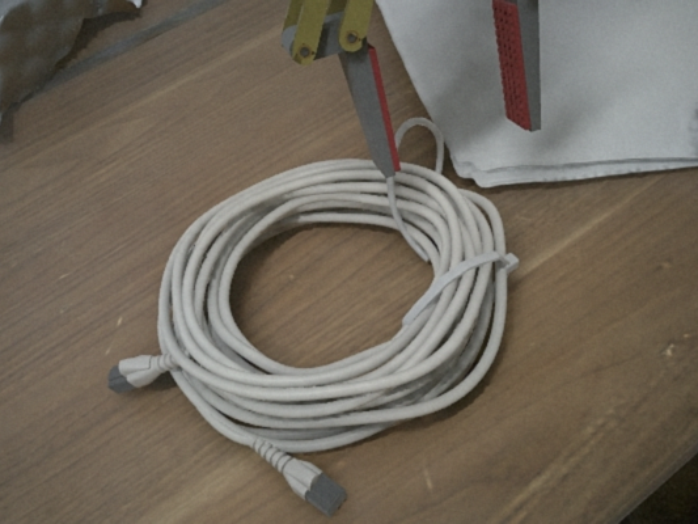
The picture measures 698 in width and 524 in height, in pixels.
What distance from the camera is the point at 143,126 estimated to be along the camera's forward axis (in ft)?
1.596

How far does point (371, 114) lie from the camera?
0.307 metres

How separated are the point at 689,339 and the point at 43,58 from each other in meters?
0.465

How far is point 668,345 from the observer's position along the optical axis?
331 mm

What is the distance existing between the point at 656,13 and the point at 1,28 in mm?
417

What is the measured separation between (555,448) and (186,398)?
17.1cm

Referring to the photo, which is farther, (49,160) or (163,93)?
(163,93)

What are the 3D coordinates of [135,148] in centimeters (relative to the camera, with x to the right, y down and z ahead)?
(-14.0, -7.4, 47.2)

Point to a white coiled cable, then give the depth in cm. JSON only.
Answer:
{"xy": [312, 397], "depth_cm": 29.2}

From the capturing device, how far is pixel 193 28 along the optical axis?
1.831ft

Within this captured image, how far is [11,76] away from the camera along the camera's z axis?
1.652 ft

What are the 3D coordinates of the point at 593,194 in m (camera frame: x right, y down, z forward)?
(0.134, -0.037, 0.395)

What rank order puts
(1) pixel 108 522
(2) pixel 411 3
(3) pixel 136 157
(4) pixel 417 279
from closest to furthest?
(1) pixel 108 522, (4) pixel 417 279, (3) pixel 136 157, (2) pixel 411 3

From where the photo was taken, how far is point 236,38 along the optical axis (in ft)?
1.774

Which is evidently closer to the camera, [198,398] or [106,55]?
[198,398]

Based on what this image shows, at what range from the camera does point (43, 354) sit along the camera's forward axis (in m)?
0.374

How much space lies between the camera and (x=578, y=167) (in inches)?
15.74

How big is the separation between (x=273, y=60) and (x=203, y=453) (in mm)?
299
